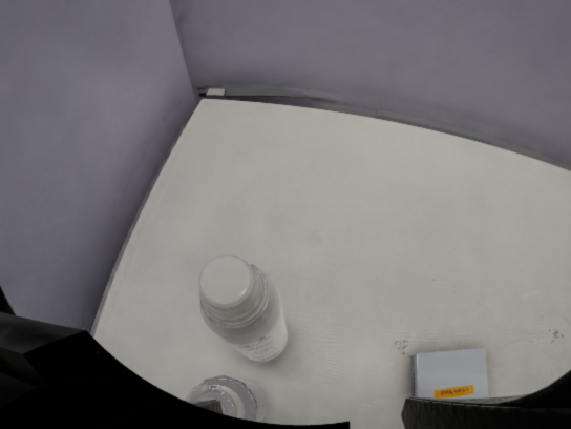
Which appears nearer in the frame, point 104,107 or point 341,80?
point 104,107

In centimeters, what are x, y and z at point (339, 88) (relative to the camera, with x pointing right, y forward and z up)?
(7.2, 40.9, 17.2)

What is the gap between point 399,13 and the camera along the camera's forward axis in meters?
0.29

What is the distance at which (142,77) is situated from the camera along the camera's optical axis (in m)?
0.33

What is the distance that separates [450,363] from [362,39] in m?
0.36

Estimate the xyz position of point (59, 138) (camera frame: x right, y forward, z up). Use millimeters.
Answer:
(-202, 231, 70)

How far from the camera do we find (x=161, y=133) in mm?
405

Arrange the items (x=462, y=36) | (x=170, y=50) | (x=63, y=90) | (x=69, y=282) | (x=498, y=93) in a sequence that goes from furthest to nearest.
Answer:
1. (x=170, y=50)
2. (x=498, y=93)
3. (x=462, y=36)
4. (x=69, y=282)
5. (x=63, y=90)

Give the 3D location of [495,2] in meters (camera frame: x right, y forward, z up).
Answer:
(0.222, 0.239, 0.233)

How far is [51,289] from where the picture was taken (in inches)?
9.53

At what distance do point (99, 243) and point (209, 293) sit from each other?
0.821ft

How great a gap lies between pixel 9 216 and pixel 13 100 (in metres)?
0.09

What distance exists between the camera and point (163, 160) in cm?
42.6

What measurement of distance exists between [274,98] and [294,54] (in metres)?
0.09

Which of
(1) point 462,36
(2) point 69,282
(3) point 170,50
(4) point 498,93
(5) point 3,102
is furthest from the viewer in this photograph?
(3) point 170,50

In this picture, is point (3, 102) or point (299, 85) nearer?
point (3, 102)

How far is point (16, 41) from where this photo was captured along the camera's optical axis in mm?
155

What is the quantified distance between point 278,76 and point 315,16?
0.353 ft

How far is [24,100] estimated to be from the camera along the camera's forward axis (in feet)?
0.60

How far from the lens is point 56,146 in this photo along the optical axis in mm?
229

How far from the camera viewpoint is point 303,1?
31.1cm

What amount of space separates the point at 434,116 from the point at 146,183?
0.40 meters
